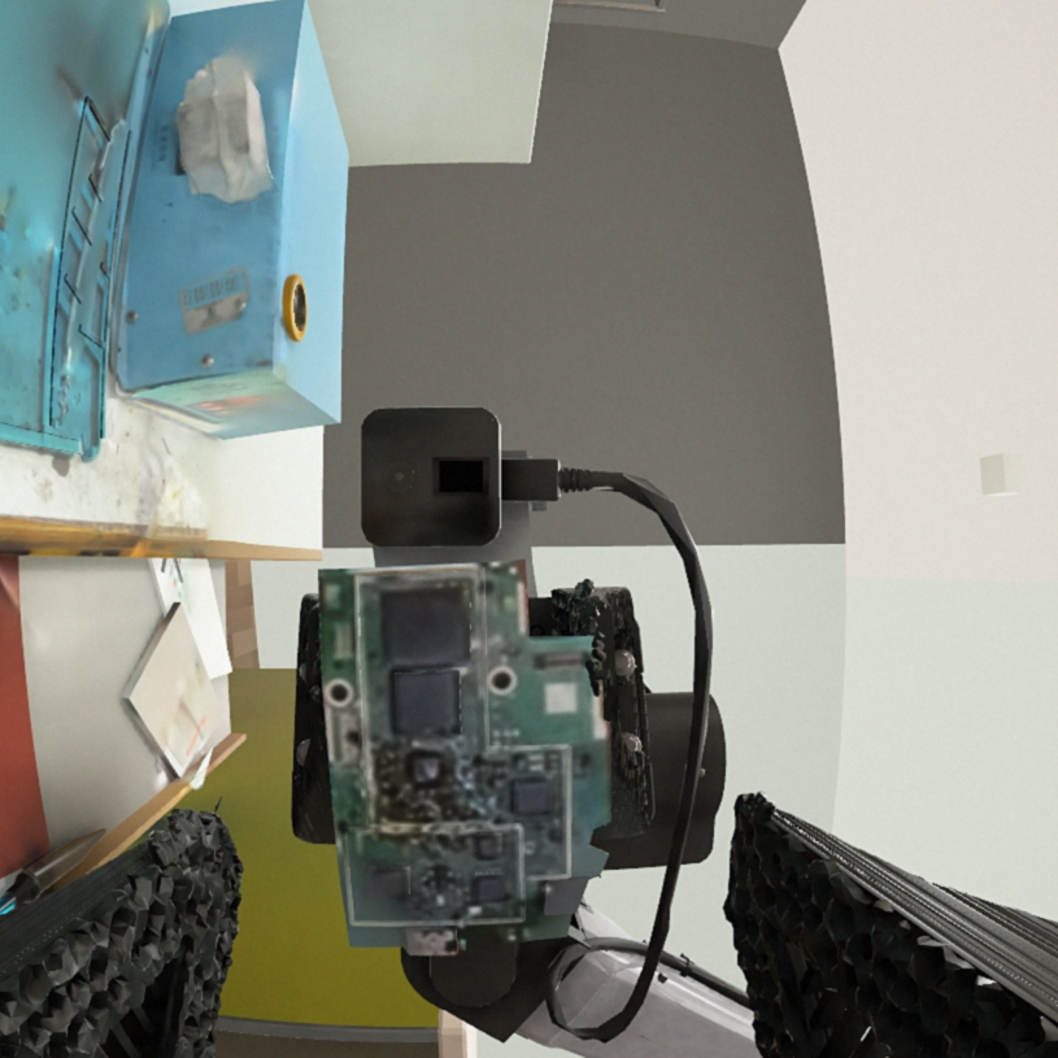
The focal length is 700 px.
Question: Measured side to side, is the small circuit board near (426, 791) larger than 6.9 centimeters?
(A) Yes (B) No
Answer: (B) No

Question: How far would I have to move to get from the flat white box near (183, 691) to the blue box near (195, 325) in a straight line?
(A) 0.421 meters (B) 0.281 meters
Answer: (B) 0.281 meters

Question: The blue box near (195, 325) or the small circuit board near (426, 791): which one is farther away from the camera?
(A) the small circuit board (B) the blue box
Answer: (B) the blue box

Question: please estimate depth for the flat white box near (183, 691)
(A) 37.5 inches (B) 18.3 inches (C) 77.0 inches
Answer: (B) 18.3 inches

